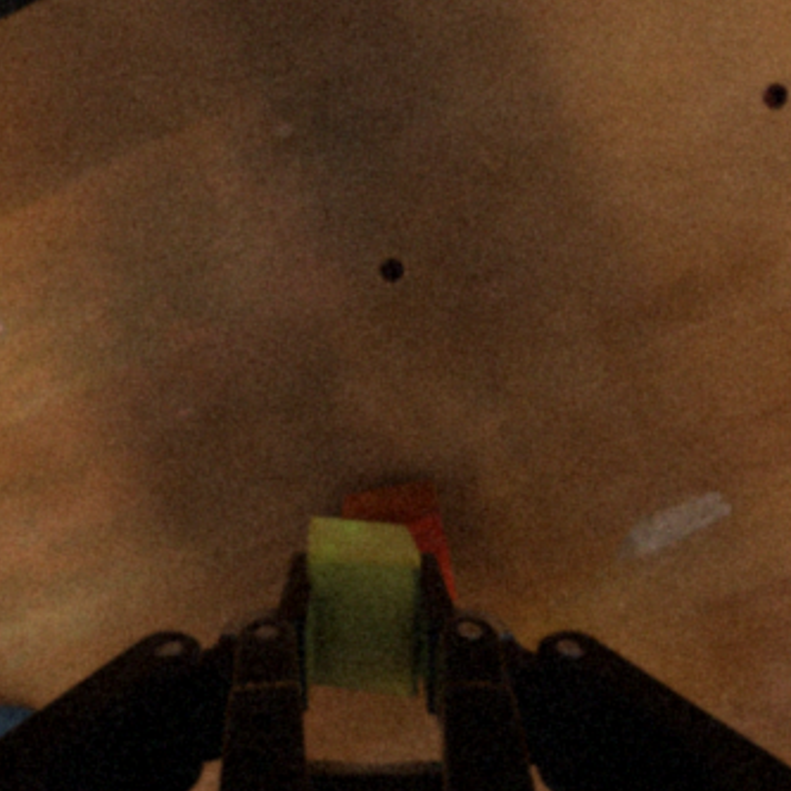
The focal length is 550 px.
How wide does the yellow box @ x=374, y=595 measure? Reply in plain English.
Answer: Just about 0.027 m.
